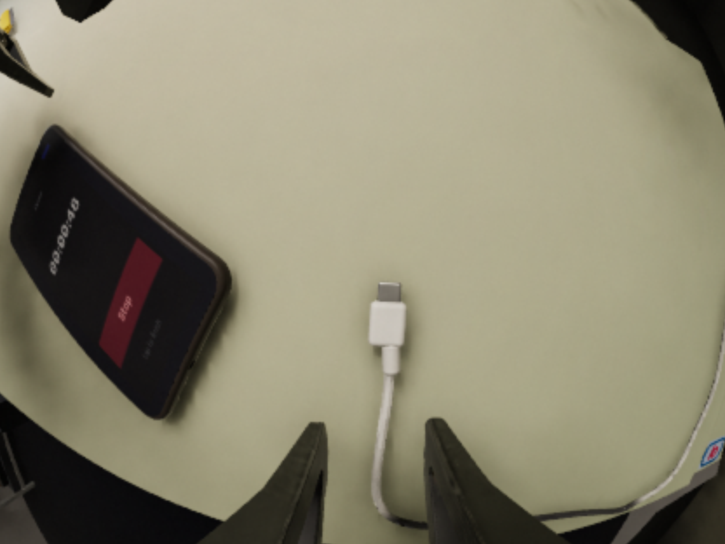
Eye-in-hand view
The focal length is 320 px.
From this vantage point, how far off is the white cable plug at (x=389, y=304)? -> ~109 millimetres
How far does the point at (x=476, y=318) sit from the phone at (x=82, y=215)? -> ~184 millimetres
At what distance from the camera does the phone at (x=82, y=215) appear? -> ~110 millimetres
